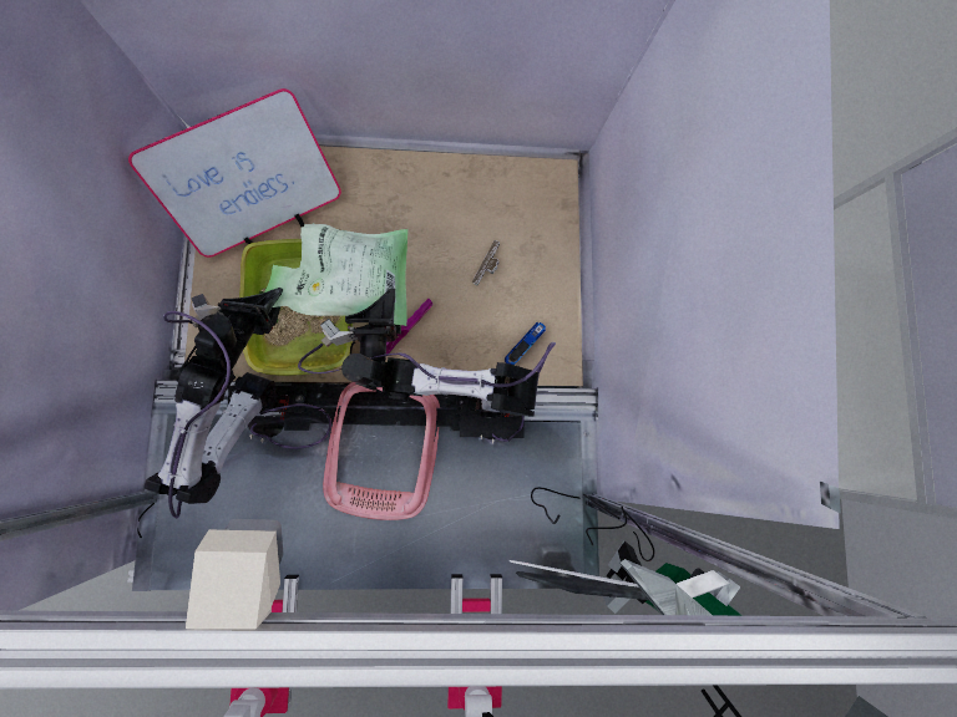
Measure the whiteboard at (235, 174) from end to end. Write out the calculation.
Actual size ≈ 42.0 cm
Edge pixels: (164, 207), (316, 138)
Size in the image = sqrt((316 - 164)^2 + (207 - 138)^2) = 167 px
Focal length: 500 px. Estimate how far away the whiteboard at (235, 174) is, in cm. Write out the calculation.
Depth = focal length * actual size / size in the image = 500 * 42.0 / 167 = 125.7 cm
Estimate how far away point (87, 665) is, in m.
0.361
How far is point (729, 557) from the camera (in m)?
0.704
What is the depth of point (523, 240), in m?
1.480
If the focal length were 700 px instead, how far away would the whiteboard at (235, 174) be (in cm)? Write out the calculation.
Depth = focal length * actual size / size in the image = 700 * 42.0 / 167 = 176.0 cm
